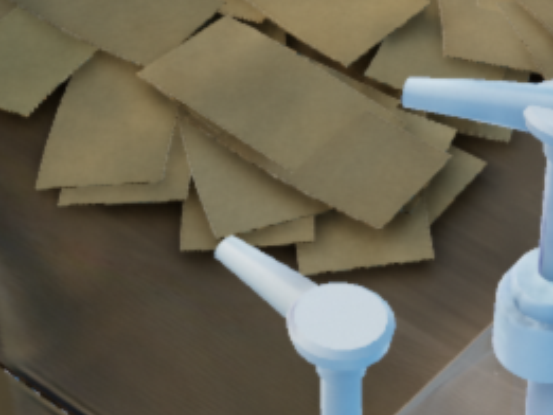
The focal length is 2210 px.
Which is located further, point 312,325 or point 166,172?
point 166,172

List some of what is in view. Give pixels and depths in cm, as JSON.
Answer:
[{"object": "rectangular card", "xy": [87, 1], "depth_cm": 112.6}]

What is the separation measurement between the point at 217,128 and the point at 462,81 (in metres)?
0.410

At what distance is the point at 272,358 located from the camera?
3.139 feet

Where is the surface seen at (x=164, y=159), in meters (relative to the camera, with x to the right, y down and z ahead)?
(-0.053, -0.022, 1.037)

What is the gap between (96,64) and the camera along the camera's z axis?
1.095m

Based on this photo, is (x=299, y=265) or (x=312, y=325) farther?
(x=299, y=265)

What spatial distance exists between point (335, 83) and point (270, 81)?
0.103 ft

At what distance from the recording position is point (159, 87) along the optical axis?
106.1 centimetres

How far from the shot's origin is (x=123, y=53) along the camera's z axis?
1091 millimetres

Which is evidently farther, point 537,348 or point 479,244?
point 479,244

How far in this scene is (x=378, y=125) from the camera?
1.037m

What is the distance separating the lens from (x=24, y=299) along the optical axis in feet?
3.234

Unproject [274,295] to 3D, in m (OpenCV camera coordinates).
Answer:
(-0.001, 0.023, 0.577)

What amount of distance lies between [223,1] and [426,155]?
0.155m

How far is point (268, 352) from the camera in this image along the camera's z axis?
960 millimetres

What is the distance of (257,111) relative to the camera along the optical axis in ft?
3.420

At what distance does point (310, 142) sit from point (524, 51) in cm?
13.2
